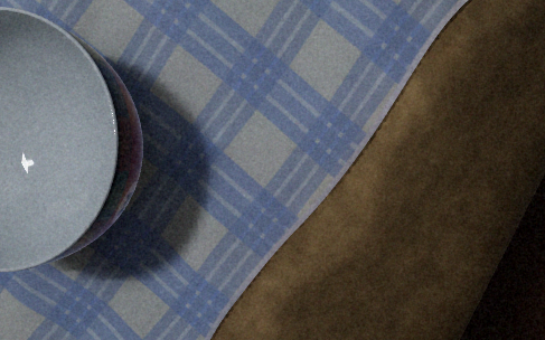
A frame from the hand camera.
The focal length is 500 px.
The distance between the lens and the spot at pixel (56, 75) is 28.1 centimeters.
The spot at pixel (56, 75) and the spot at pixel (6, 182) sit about 6.2 centimeters from each other.
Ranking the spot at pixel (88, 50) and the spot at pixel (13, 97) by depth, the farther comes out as the spot at pixel (13, 97).
